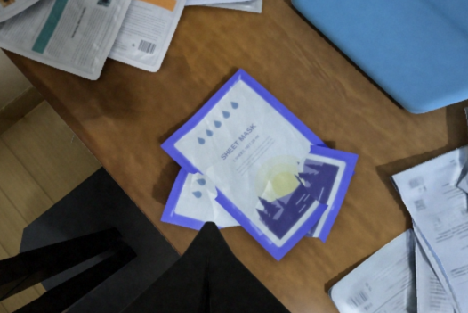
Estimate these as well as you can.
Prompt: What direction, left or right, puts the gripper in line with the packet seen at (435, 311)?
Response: right

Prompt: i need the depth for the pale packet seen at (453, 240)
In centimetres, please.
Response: roughly 17.2 cm

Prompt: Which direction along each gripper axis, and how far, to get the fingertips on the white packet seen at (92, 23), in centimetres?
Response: left by 13.6 cm, then up by 13.8 cm, then forward by 18.9 cm

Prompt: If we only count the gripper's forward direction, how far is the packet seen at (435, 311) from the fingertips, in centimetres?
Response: roughly 3.0 cm

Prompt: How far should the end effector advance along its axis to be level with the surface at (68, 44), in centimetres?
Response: roughly 18.0 cm

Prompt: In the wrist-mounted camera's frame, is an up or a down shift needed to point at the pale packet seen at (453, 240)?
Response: down

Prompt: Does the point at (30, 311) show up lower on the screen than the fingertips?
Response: yes

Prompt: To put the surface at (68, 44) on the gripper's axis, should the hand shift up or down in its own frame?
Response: up

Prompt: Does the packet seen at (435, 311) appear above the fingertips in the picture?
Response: no

